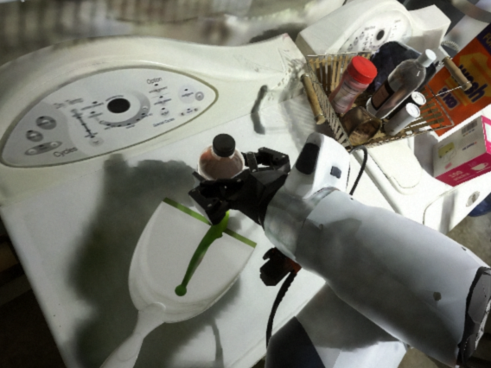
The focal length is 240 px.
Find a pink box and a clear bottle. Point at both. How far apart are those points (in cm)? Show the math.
Pink box: at (470, 143), depth ≈ 59.1 cm
Clear bottle: at (391, 92), depth ≈ 58.0 cm
Offset across the image ≈ 23.9 cm
Depth offset = 59.1 − 58.0 = 1.1 cm
Total distance = √(offset across the image² + depth offset²) = √(23.9² + 1.1²) = 23.9 cm
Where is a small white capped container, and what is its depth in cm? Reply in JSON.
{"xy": [404, 120], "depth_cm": 59.3}
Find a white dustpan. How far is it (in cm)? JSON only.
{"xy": [156, 265], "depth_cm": 42.1}
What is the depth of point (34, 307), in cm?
103.3
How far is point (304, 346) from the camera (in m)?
0.198
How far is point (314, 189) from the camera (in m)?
0.218
